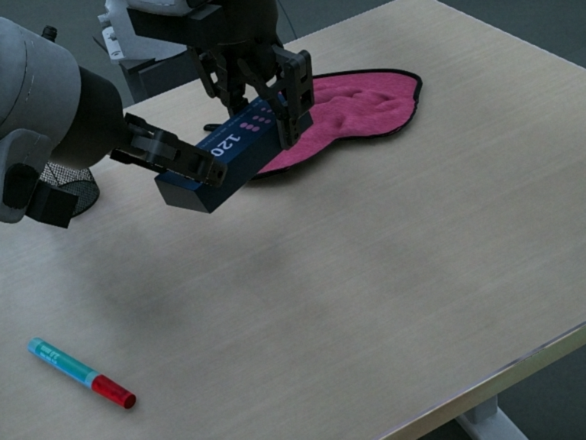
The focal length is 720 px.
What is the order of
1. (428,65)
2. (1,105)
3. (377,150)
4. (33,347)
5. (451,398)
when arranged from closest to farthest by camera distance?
1. (1,105)
2. (451,398)
3. (33,347)
4. (377,150)
5. (428,65)

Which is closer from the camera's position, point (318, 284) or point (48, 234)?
point (318, 284)

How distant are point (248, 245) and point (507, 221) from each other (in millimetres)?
269

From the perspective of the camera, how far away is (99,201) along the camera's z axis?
89.5cm

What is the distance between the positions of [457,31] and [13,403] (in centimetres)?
77.8

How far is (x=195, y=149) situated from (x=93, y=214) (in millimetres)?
366

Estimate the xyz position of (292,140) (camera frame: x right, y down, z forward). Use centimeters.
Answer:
(0.0, -7.5, 68.4)

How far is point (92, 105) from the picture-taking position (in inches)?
20.14

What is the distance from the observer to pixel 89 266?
0.797m

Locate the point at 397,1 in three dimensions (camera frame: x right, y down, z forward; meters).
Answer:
(0.172, -0.361, 1.181)

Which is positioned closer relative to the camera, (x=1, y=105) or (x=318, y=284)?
(x=1, y=105)

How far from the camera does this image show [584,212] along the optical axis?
27.73 inches

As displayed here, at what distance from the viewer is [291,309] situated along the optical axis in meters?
0.682

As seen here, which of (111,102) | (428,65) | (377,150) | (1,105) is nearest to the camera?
(1,105)

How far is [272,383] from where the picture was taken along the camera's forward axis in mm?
618

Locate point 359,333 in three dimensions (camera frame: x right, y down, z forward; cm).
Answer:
(6.0, 10.2, 64.2)

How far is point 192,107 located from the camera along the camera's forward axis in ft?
3.403

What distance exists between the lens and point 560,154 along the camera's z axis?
0.782 metres

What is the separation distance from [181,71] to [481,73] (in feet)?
1.670

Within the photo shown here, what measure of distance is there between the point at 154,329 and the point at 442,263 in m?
0.287

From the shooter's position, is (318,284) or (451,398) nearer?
(451,398)

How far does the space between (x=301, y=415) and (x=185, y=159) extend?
22.8cm

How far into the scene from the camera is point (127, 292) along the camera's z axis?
750 mm
